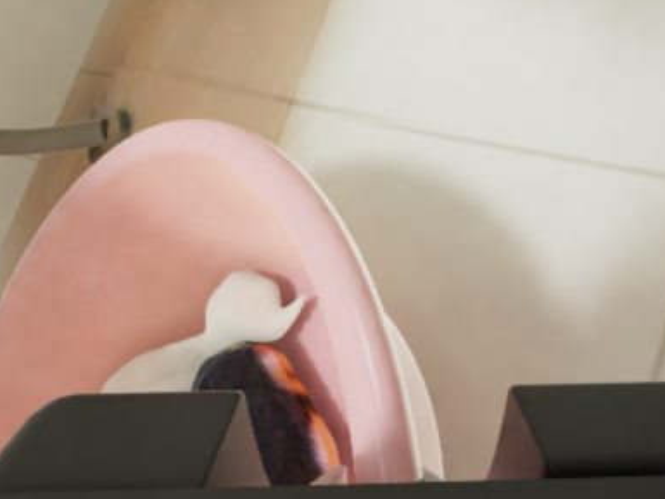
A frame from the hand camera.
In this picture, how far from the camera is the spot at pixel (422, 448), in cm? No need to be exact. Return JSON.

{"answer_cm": 20}

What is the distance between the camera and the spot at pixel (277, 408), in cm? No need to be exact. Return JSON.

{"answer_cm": 26}

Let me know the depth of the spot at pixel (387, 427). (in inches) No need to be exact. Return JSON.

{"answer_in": 5}

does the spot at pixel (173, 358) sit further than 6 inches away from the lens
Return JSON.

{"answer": true}

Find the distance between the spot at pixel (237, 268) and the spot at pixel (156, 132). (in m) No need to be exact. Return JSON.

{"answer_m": 0.11}

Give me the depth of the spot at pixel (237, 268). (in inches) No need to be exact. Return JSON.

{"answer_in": 13}

